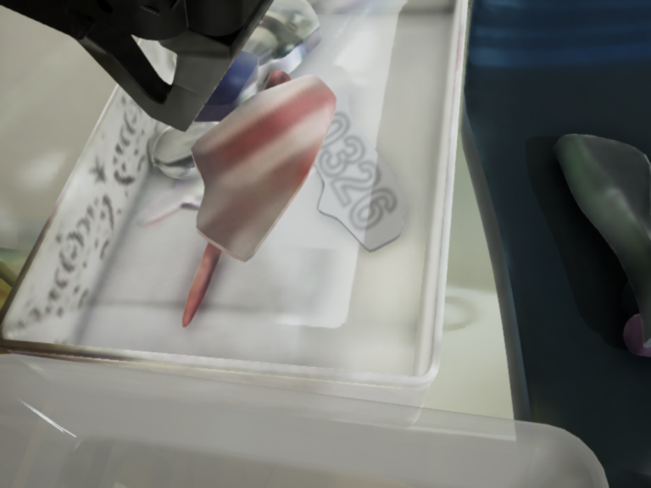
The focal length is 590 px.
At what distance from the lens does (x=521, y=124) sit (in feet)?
0.892

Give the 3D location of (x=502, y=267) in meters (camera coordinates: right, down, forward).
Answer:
(0.072, 0.009, 0.239)

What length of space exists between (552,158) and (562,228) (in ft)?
0.123

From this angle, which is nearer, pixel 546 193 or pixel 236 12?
pixel 236 12

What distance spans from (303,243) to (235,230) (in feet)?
0.387

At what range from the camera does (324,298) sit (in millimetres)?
258

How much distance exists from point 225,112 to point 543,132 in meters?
0.158

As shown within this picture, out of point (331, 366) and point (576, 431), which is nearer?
point (576, 431)

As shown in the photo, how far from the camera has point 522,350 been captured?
211 mm

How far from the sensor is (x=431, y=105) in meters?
0.313

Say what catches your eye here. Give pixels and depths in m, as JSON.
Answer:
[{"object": "pale grey tag", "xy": [362, 191], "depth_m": 0.284}, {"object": "thin red rod", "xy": [203, 270], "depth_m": 0.265}]

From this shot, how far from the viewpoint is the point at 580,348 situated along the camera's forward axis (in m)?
0.210

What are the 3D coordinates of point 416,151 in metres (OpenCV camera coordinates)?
(0.046, -0.047, 0.297)

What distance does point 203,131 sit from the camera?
31.3 centimetres

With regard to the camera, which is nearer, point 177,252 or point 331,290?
point 331,290

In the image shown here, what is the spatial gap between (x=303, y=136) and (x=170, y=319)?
0.427 feet

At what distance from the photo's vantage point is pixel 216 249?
0.271m

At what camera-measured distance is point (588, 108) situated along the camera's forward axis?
10.77 inches
